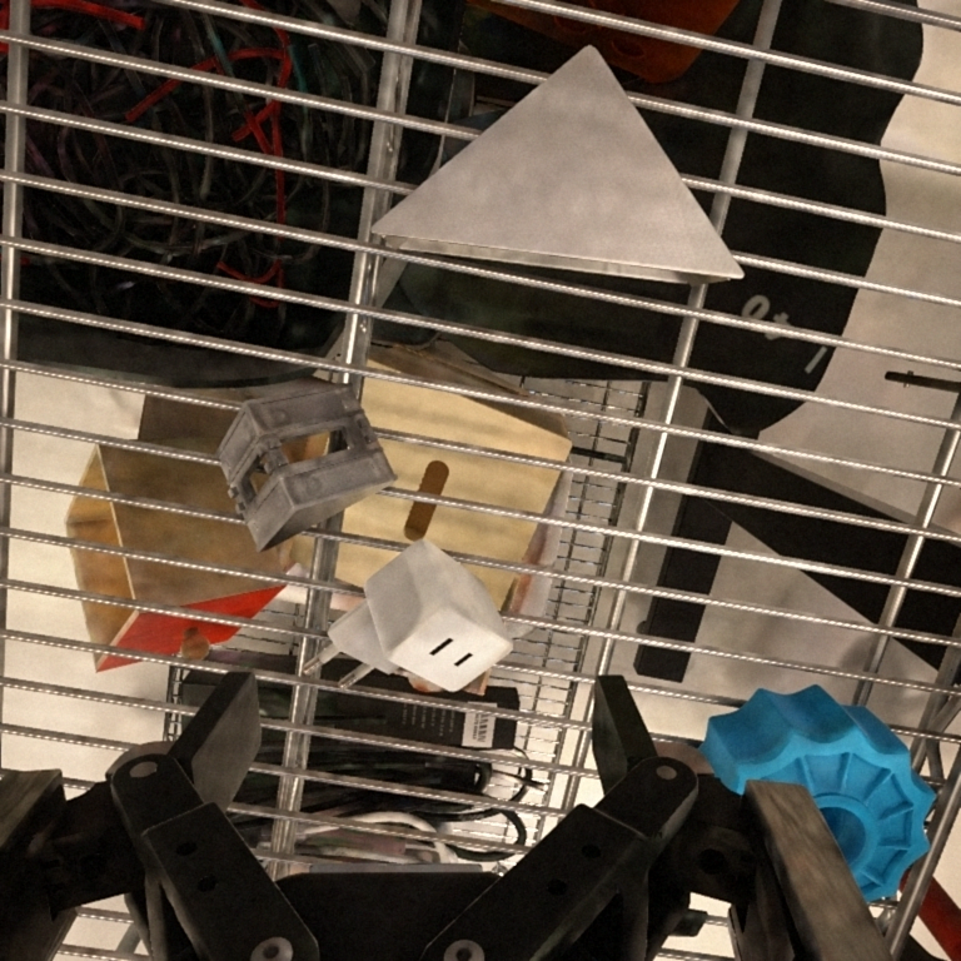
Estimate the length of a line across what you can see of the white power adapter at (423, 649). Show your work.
Physical size ≈ 4.6 cm
Endpoints: (361, 601), (467, 684)
Size in the image = sqrt((467 - 361)^2 + (684 - 601)^2) = 135 px
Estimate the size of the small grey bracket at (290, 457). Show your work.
Physical size ≈ 5.4 cm
Endpoints: (230, 488), (367, 420)
Size in the image = sqrt((367 - 230)^2 + (488 - 420)^2) = 153 px
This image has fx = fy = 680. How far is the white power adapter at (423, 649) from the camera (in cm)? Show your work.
Depth = focal length * physical size / size in the image = 680 * 4.6 / 135 = 23.2 cm
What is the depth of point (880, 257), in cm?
89.8
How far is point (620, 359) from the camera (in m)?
0.232
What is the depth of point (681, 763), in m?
0.131
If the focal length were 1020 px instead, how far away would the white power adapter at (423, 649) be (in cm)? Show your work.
Depth = focal length * physical size / size in the image = 1020 * 4.6 / 135 = 34.8 cm
